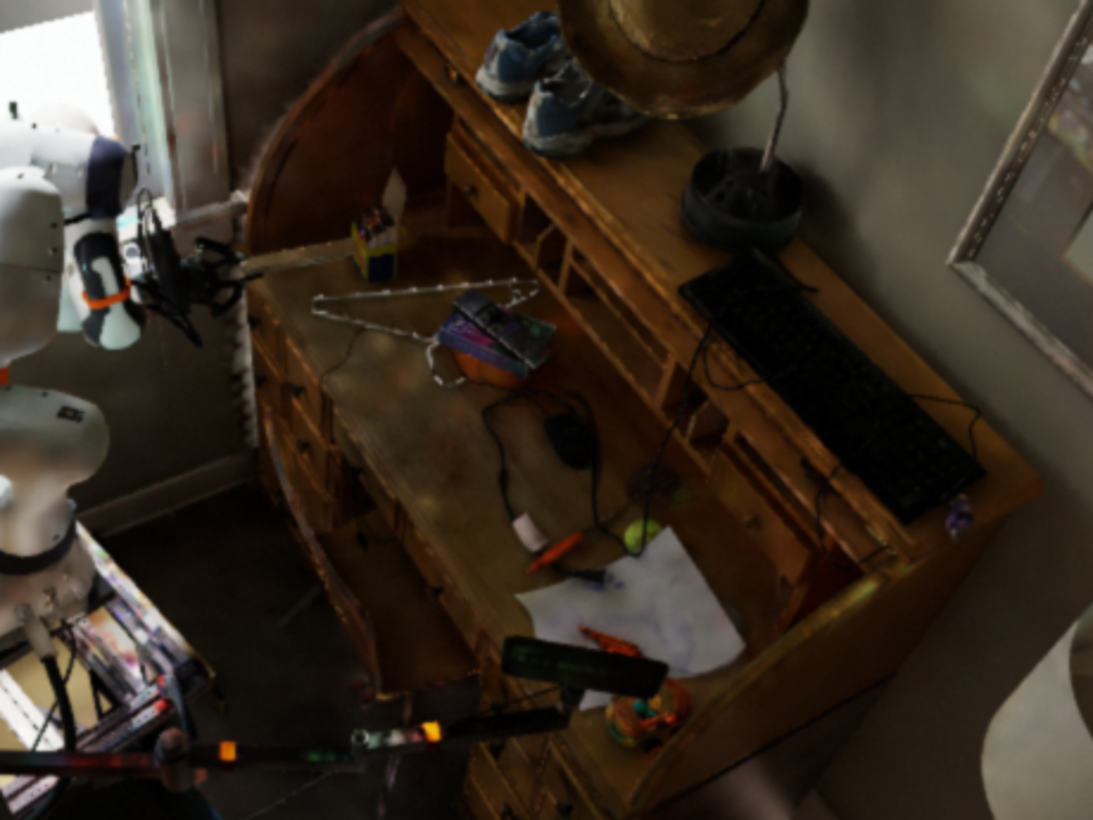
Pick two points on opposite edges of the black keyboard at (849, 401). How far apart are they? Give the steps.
Real size ~ 37.9 cm
Edge pixels: (744, 296), (947, 500)
Size in the image = sqrt((947 - 744)**2 + (500 - 296)**2) = 288 px
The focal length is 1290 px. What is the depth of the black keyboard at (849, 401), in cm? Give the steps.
Depth = focal length * real size / size in the image = 1290 * 37.9 / 288 = 169.8 cm
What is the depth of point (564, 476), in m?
2.08
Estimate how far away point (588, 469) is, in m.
2.10
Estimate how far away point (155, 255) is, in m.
2.02
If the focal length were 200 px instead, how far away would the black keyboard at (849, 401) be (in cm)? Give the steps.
Depth = focal length * real size / size in the image = 200 * 37.9 / 288 = 26.3 cm
